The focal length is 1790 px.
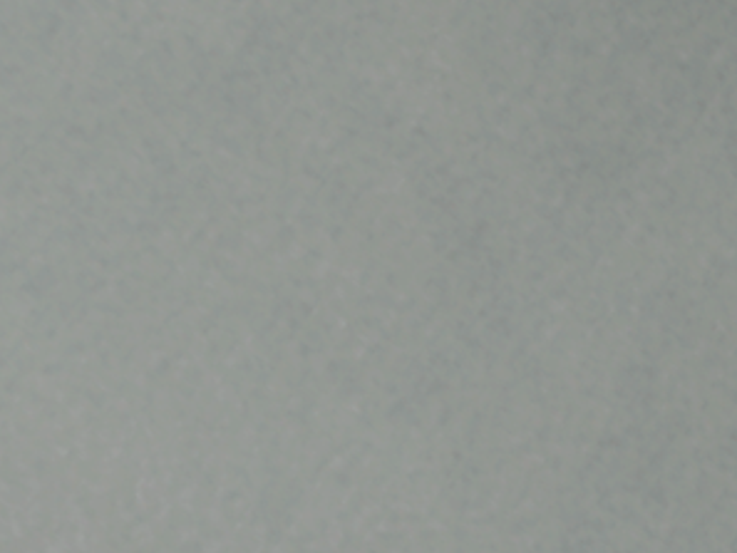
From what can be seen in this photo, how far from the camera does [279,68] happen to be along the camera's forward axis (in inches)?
9.64

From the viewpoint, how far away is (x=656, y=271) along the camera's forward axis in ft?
0.857

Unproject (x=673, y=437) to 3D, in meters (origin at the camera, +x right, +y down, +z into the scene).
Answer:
(0.043, 0.023, 0.261)

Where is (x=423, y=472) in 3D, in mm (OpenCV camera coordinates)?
(7, 27, 249)

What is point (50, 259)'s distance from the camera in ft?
0.766

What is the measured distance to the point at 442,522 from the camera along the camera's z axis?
0.249m

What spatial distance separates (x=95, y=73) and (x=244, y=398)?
4.8 centimetres

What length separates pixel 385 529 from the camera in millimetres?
246

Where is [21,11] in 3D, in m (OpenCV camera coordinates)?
(-0.046, -0.035, 0.234)

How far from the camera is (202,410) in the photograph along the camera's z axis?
0.239 m

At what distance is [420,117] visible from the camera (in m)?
0.251

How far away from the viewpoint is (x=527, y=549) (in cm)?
25.3

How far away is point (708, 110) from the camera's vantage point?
0.870 feet
